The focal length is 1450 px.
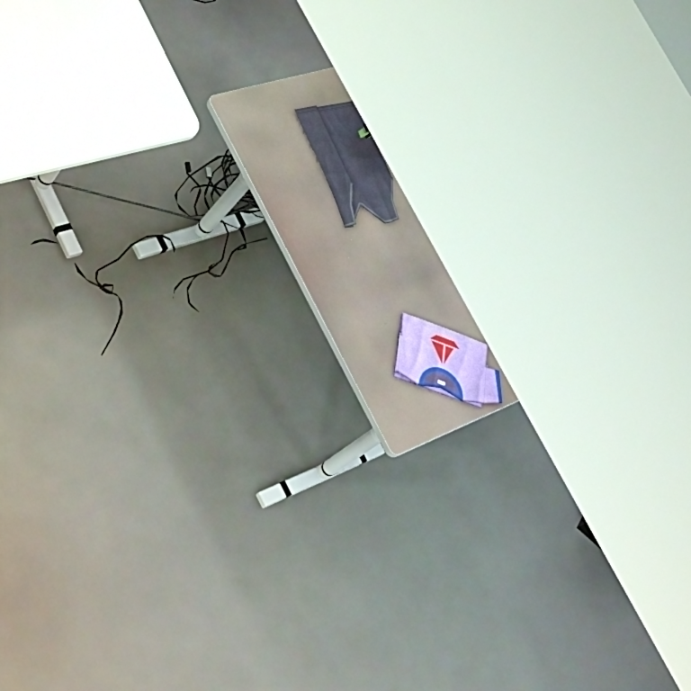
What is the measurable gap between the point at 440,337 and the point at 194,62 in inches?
68.44

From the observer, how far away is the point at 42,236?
4.87 metres

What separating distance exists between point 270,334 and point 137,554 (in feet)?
3.23

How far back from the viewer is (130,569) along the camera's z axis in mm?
4551

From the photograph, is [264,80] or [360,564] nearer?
[360,564]

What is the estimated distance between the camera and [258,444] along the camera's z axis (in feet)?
16.24

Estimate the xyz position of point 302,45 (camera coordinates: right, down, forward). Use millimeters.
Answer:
(-170, -1195, 5761)

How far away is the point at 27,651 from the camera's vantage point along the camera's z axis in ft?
14.09

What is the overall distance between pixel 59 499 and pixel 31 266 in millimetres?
806

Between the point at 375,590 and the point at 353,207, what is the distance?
4.493 feet

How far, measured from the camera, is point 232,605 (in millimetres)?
4669

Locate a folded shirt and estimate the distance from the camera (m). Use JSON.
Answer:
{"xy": [363, 160], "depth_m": 4.509}

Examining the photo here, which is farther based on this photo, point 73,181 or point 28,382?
point 73,181

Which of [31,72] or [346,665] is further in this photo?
[346,665]

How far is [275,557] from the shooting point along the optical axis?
15.789ft

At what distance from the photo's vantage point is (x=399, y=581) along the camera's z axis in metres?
5.00

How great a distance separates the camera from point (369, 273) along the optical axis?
4.35 m

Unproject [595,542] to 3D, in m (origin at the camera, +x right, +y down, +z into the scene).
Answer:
(0.945, 0.748, 5.476)
